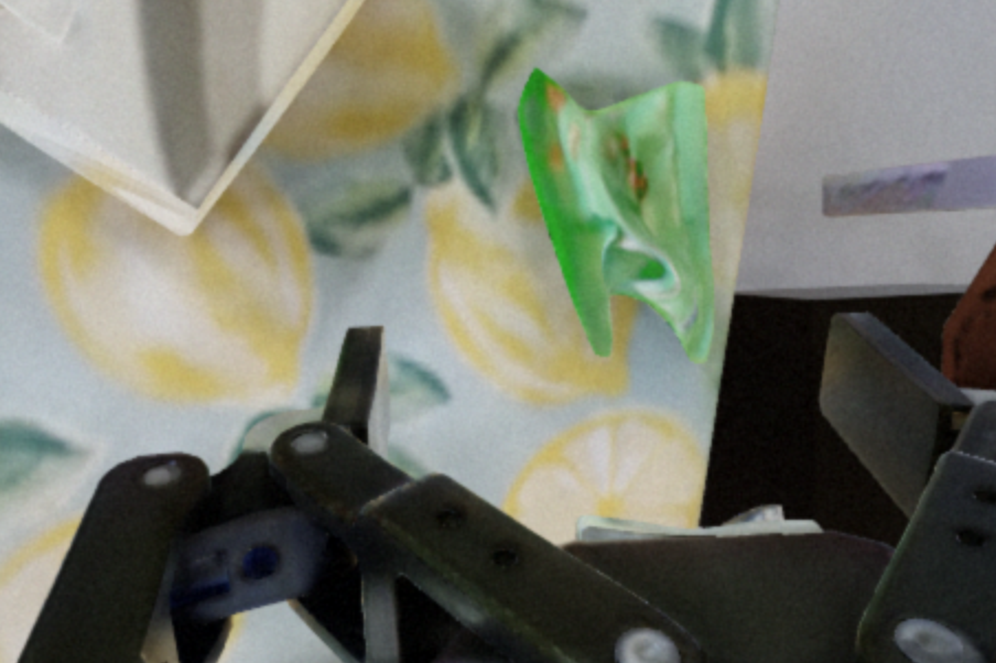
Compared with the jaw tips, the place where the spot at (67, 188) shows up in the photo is higher.
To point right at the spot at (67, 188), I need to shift 12.9 cm left and 1.7 cm up.
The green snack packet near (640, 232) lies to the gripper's right.
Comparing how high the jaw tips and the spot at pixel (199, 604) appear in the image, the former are higher.
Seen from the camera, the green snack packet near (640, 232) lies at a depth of 24.7 cm.
